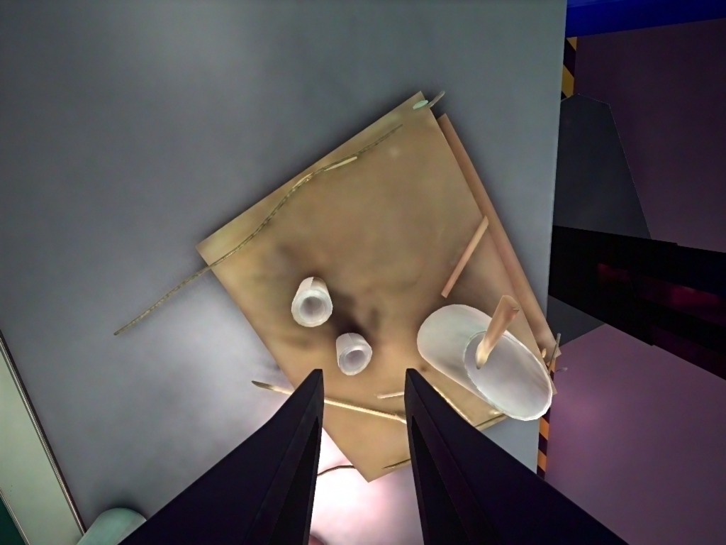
depth to the spot at pixel (497,150) ... 14.8 centimeters
distance from the long thin rod at (348,404) to the wooden stick at (485,348) ... 8.9 centimeters
the spot at pixel (249,353) depth (from camera) ... 17.0 centimeters
the thin stick at (459,267) camera range ... 14.7 centimeters
nearer item, the short white hollow cylinder at (306,301) vs the long thin rod at (348,404) ... The short white hollow cylinder
distance from camera to the spot at pixel (411,4) ... 13.2 centimeters
distance camera to the wooden stick at (485,348) ... 11.0 centimeters
